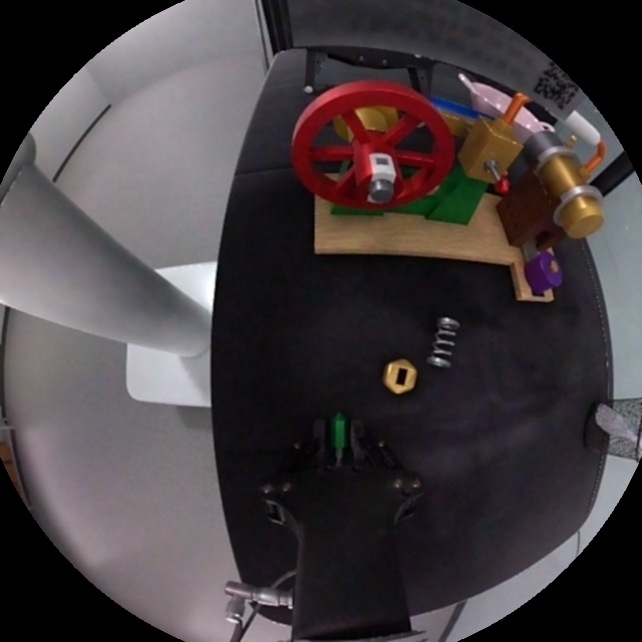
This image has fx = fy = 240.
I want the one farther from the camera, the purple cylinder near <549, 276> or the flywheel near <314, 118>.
The purple cylinder is further.
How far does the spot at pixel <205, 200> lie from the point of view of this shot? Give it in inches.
Depth: 43.8 inches.
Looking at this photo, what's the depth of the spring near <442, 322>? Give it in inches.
7.2 inches from the camera.
